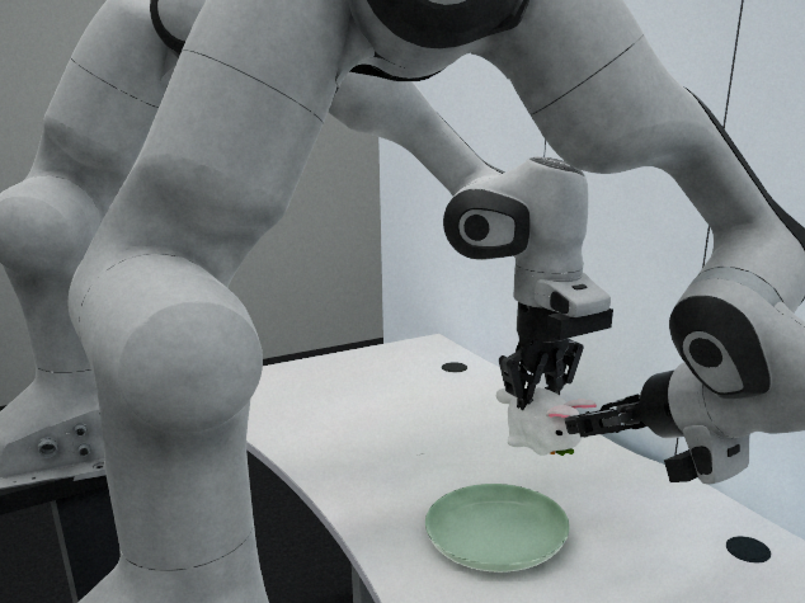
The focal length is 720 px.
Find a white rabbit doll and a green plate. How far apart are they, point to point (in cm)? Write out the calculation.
White rabbit doll: pixel (536, 420), depth ≈ 96.5 cm
Green plate: pixel (517, 540), depth ≈ 100.6 cm
Difference across the image ≈ 17.2 cm
Depth difference = 100.6 − 96.5 = 4.1 cm
Distance = √(difference across the image² + depth difference²) = √(17.2² + 4.1²) = 17.7 cm
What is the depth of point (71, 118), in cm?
85.0
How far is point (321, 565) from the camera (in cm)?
214.2
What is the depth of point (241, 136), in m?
0.499
